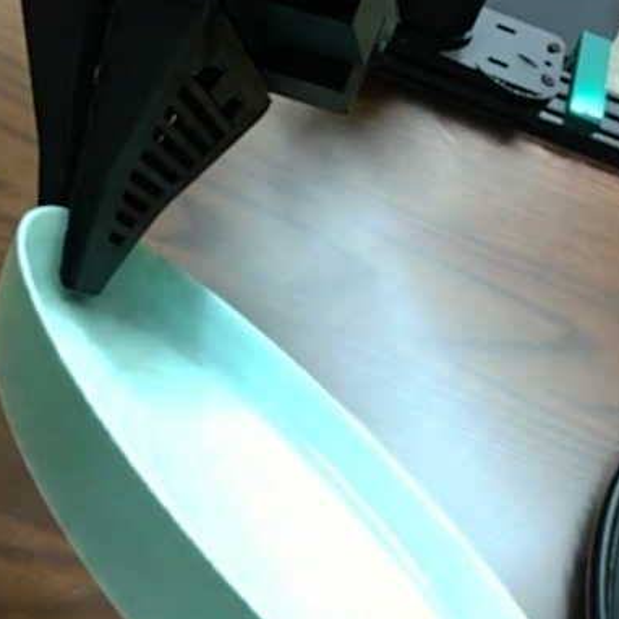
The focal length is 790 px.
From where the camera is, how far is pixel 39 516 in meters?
0.36

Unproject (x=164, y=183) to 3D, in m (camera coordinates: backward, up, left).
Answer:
(-0.211, 0.033, 0.039)

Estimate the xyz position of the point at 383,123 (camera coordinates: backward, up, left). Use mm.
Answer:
(-561, 129, -51)

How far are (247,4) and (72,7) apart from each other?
0.04 metres

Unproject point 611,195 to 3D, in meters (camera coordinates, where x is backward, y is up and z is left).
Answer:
(-0.576, 0.080, -0.213)

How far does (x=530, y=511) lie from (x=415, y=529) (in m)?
0.18

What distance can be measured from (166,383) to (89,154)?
0.07m

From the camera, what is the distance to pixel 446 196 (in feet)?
1.76

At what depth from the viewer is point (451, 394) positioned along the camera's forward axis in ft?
1.49

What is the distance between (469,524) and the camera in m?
0.41

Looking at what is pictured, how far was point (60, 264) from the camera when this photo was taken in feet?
0.64

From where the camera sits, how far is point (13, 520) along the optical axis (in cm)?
35.7

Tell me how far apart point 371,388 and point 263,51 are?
258 millimetres

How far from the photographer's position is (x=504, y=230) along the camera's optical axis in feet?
1.75

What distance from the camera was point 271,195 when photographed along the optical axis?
50.2cm

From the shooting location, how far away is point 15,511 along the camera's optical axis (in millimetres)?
360
